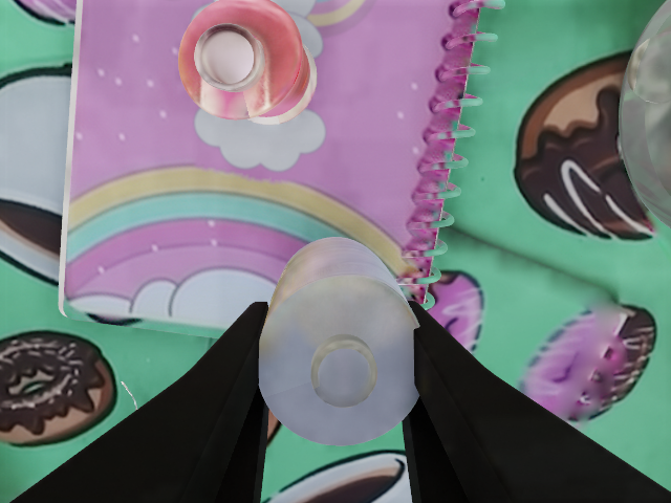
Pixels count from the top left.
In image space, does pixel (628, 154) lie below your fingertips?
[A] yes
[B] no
[B] no
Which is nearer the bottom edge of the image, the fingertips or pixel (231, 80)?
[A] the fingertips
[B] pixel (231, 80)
[A] the fingertips
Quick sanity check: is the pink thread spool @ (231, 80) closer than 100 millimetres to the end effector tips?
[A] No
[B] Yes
[B] Yes
